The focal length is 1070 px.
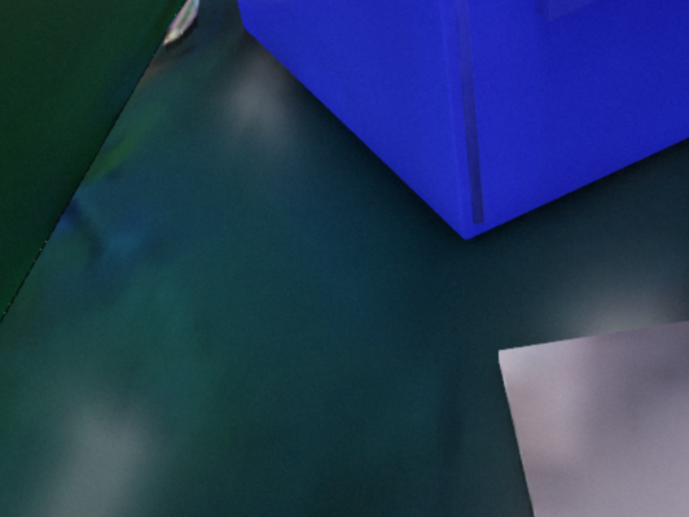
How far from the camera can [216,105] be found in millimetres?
246

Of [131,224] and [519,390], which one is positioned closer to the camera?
[519,390]

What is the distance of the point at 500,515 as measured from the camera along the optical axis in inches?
6.03

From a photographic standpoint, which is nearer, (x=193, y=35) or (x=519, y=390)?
(x=519, y=390)

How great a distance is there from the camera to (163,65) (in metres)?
0.264

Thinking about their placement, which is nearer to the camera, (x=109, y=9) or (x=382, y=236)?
(x=382, y=236)

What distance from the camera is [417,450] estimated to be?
164 millimetres

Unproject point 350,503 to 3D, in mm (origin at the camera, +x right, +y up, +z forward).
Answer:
(1, -36, 158)

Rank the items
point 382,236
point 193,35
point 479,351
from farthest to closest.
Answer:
point 193,35 > point 382,236 > point 479,351

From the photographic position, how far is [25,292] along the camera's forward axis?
0.205m

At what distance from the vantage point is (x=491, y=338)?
0.179 meters

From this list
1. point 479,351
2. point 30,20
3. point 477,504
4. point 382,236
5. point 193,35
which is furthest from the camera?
point 30,20

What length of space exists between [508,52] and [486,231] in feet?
0.117

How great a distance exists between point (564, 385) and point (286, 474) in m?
0.044

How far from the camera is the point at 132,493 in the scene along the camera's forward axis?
165 millimetres

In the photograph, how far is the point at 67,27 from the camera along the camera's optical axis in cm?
28.8

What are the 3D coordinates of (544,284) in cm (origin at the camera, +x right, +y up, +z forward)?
(3.4, -0.4, 18.7)

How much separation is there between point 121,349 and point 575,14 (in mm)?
96

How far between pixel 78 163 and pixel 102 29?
2.45 inches

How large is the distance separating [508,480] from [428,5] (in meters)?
0.073

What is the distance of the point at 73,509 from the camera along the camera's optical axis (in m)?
0.164

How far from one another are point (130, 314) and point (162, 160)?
0.049 metres

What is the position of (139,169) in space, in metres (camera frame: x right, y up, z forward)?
(-0.045, 0.020, 0.231)
